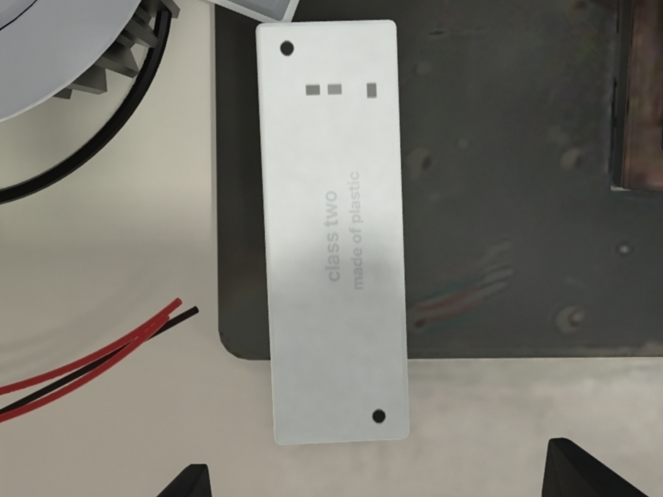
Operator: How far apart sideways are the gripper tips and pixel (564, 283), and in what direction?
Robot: 5.0 cm right, approximately.
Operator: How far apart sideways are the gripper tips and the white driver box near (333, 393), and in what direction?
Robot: 0.8 cm left, approximately.
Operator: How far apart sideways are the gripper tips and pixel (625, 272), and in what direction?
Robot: 6.6 cm right, approximately.
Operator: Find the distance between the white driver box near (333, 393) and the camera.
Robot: Depth: 14.4 cm.
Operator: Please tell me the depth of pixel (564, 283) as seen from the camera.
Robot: I'd say 16.7 cm.
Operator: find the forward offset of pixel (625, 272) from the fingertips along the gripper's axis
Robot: 6.4 cm more.
